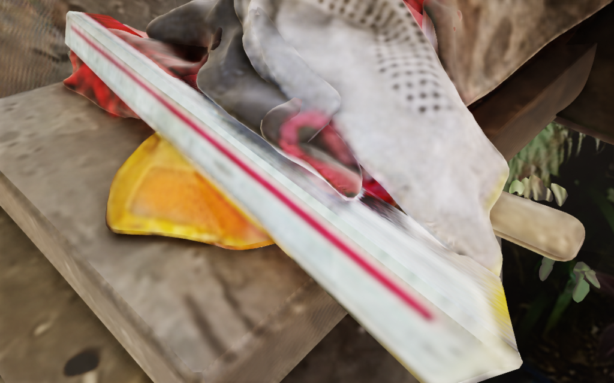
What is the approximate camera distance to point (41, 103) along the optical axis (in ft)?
0.908

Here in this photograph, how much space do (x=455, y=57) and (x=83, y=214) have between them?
0.522ft

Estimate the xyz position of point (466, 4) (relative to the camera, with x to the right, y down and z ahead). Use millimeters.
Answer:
(62, -72, 183)

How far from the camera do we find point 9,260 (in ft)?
0.744

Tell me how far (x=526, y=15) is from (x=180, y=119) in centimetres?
15.8

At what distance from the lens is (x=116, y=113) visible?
260 millimetres

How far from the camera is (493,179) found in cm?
19.4

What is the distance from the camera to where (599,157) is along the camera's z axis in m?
0.814

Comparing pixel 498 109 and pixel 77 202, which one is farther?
pixel 498 109

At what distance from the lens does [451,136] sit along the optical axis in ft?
0.493

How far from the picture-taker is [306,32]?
18.0cm

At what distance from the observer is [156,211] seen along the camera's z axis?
0.178 metres

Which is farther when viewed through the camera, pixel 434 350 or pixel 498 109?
pixel 498 109

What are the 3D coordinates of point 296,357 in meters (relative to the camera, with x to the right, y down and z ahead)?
(-0.004, 0.061, 0.174)

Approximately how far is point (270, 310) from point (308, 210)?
3.8 cm

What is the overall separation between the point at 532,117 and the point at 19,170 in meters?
0.256

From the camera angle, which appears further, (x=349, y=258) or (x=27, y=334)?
(x=27, y=334)
